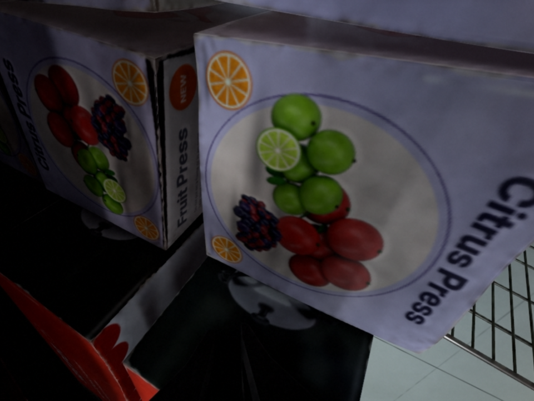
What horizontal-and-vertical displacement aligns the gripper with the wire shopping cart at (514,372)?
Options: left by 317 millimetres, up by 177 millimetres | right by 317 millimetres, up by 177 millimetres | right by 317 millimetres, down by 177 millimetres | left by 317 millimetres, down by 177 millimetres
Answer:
right by 317 millimetres, down by 177 millimetres
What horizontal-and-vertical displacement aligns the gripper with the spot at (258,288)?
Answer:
right by 17 millimetres, up by 5 millimetres
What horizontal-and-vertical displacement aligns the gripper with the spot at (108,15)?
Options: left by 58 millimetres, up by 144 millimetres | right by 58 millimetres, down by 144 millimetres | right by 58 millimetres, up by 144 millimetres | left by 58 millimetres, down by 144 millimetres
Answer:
left by 58 millimetres, up by 144 millimetres
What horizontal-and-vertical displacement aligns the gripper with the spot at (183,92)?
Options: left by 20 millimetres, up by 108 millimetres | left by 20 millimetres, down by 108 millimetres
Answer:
left by 20 millimetres, up by 108 millimetres
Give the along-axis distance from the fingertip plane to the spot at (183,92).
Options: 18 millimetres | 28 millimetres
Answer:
28 millimetres
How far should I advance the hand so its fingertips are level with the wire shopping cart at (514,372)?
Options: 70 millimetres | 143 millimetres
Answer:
143 millimetres
